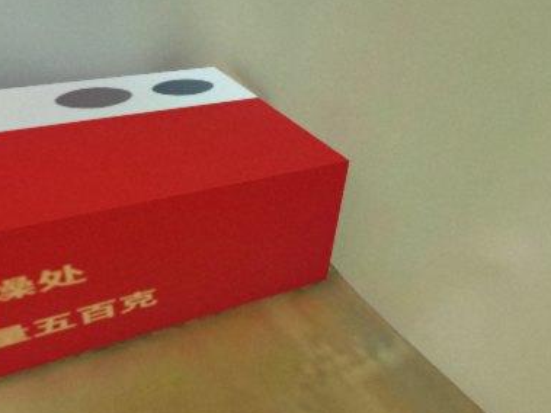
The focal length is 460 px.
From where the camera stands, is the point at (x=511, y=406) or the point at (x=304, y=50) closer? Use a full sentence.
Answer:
Weighing the point at (x=511, y=406) against the point at (x=304, y=50) for camera distance, the nearer is the point at (x=511, y=406).
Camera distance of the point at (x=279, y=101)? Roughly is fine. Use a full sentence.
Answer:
Seen from the camera, the point at (x=279, y=101) lies at a depth of 15 cm.
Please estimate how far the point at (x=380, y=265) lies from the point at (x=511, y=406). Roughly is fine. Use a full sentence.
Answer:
The distance of the point at (x=380, y=265) from the point at (x=511, y=406) is about 4 cm.
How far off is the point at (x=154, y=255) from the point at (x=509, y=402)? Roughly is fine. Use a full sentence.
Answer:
Taking depth into account, the point at (x=509, y=402) and the point at (x=154, y=255) are 7 cm apart.
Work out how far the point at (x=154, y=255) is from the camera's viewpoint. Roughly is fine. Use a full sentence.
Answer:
The range from the camera to the point at (x=154, y=255) is 9 cm.
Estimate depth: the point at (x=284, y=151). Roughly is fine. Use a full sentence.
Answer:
Along the camera's viewing axis, the point at (x=284, y=151) is 10 cm out.
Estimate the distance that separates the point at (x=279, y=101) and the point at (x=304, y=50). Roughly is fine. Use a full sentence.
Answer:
The real-world distance between the point at (x=279, y=101) and the point at (x=304, y=50) is approximately 2 cm.
